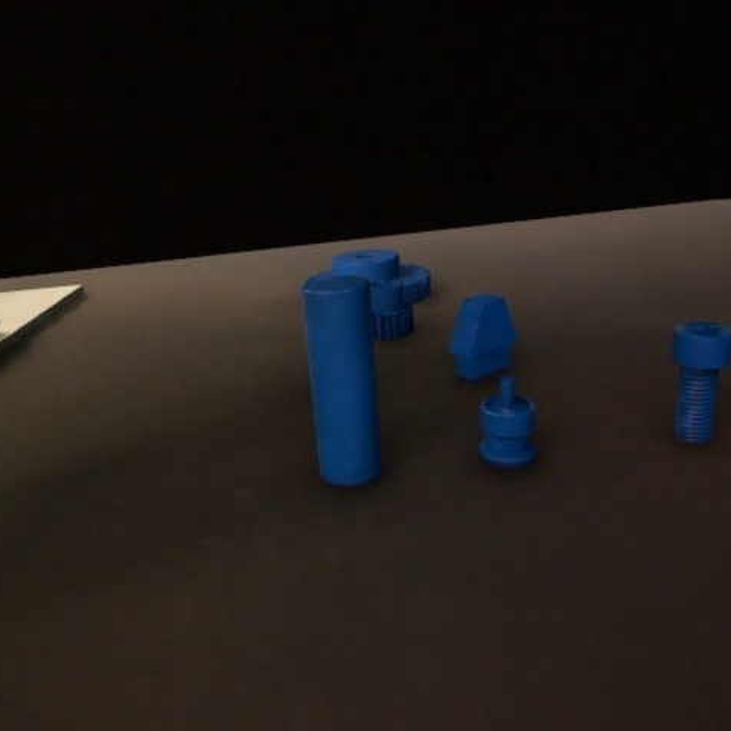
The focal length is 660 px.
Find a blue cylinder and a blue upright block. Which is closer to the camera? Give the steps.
Blue cylinder: pixel (329, 340), depth: about 14.6 cm
Blue upright block: pixel (483, 351), depth: about 20.8 cm
Compare the depths: 14.6 < 20.8
Answer: blue cylinder
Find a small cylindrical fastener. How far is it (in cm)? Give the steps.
Position in the image: (707, 343)
Edges: (703, 322), (703, 441)
Size in pixels = 441 - 322 = 119 px
Actual size: about 2.9 cm
Distance = focal length * actual size / size in pixels = 660 * 2.9 / 119 = 16.1 cm
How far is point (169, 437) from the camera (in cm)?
19.9
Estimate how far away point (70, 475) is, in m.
0.182
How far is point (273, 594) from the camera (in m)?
0.126
